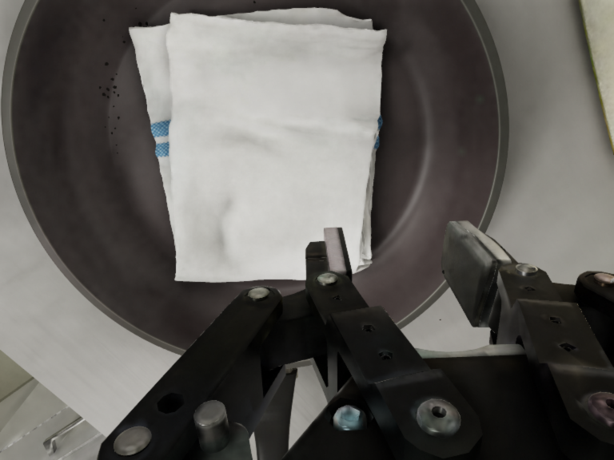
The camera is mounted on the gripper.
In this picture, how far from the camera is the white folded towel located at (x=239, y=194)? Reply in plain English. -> Relative to the camera, the white folded towel located at (x=239, y=194) sits at a depth of 12.7 inches.
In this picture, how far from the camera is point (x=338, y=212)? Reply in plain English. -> Relative to the camera, point (x=338, y=212) sits at a depth of 12.4 inches.
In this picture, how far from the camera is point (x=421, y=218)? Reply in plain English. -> Relative to the camera, point (x=421, y=218) sits at a depth of 13.6 inches.
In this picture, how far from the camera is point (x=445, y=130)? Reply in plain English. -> Relative to the camera, point (x=445, y=130) sits at a depth of 12.5 inches.
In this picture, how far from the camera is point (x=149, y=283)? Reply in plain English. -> Relative to the camera, point (x=149, y=283) sits at a depth of 13.9 inches.
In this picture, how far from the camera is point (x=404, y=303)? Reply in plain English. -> Relative to the camera, point (x=404, y=303) sits at a depth of 13.1 inches.
